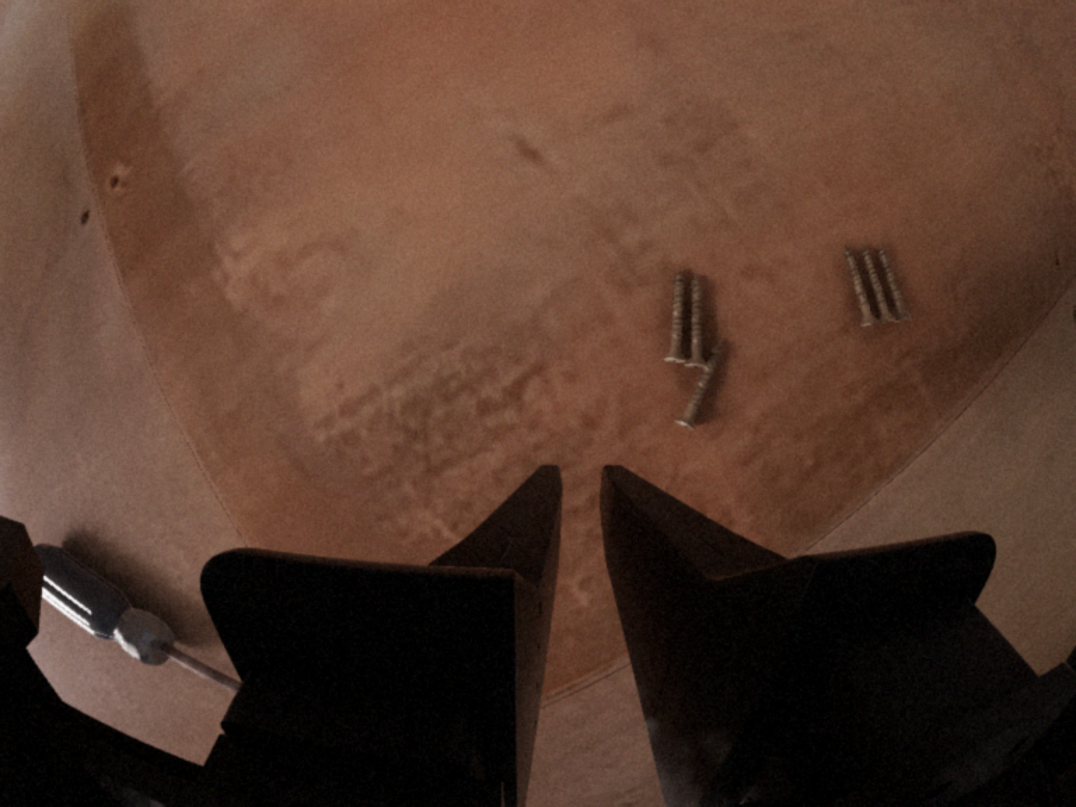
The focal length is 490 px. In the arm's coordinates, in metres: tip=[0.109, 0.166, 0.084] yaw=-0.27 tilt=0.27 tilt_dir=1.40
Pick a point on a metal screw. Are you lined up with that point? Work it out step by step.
Metal screw: pixel (695, 360)
Going straight down, the gripper lands at: (569, 453)
Gap right in the picture ≈ 0.038 m
Gap up in the picture ≈ 0.029 m
Picture right, in the arm's axes = (cos(yaw), sin(yaw)) = (cos(-0.27), sin(-0.27)) = (0.964, -0.267)
Picture up, in the arm's axes = (-sin(yaw), cos(yaw)) = (0.267, 0.964)
Move = gap right * picture right + gap up * picture up = 0.038 * (0.964, -0.267) + 0.029 * (0.267, 0.964) = (0.044, 0.018) m
Target = tip + move = (0.109, 0.166) + (0.044, 0.018) = (0.153, 0.184) m
Length of the move = sqrt(0.044^2 + 0.018^2) = 0.048 m
Lined up (within 0.02 m)? 0.048 >= 0.02, so no
